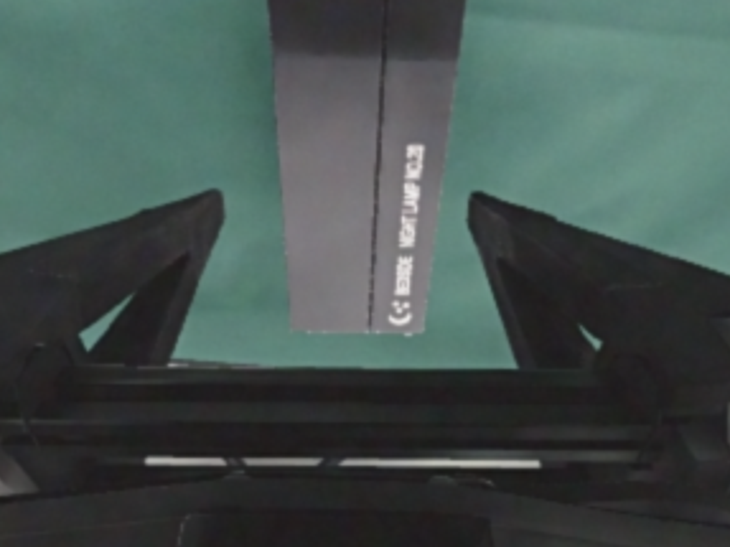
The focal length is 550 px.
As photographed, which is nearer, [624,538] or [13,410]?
[624,538]

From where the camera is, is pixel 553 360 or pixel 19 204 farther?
pixel 19 204

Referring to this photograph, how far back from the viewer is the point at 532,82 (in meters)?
0.243

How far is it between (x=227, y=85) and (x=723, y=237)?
0.882 ft

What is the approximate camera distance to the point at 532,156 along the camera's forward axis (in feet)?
0.877

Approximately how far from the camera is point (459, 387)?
91 mm

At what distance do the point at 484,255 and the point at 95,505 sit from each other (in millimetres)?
119

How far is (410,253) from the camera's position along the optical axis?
191 millimetres

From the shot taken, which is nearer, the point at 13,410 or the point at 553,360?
the point at 13,410

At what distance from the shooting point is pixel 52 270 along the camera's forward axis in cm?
9.2

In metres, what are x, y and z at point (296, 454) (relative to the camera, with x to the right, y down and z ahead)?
(-0.011, 0.028, 0.090)

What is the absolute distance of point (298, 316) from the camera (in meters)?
0.210

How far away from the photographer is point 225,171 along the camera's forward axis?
268 millimetres

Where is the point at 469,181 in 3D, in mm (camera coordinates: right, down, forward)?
(51, -47, 276)

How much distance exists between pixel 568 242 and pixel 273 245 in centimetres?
20.6

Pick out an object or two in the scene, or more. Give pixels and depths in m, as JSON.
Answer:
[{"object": "grey box", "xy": [342, 64], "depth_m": 0.147}]

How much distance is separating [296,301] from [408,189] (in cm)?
6.2

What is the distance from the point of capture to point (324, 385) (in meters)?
0.090
